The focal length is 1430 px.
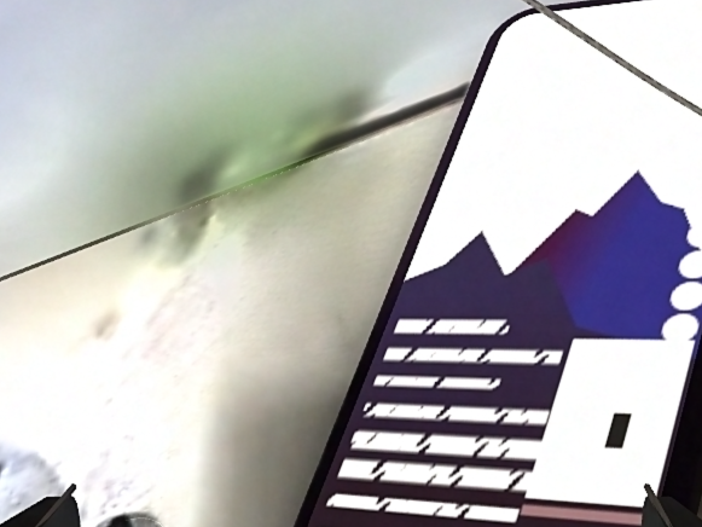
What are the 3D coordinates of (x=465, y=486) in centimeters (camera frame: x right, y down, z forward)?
(2.1, 4.2, 26.7)

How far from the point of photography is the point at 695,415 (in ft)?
0.831

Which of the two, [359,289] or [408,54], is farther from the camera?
[408,54]

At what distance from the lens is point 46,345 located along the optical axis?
0.370 meters

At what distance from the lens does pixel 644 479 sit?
0.250 m

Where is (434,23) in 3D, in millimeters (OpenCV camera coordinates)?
(22, -64, 381)

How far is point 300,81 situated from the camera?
0.393 metres

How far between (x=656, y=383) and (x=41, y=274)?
19.2cm

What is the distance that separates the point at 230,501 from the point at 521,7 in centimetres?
14.9

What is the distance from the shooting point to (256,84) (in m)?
0.402

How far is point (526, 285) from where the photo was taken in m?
0.292

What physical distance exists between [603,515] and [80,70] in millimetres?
262

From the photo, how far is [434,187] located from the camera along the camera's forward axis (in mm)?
325

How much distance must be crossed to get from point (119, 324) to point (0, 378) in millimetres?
35

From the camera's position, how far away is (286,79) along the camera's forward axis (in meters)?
0.396

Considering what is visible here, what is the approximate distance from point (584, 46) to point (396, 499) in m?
0.121

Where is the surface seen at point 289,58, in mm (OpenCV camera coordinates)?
(-17, -58, 402)

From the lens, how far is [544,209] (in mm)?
304

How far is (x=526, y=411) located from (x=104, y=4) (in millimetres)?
257
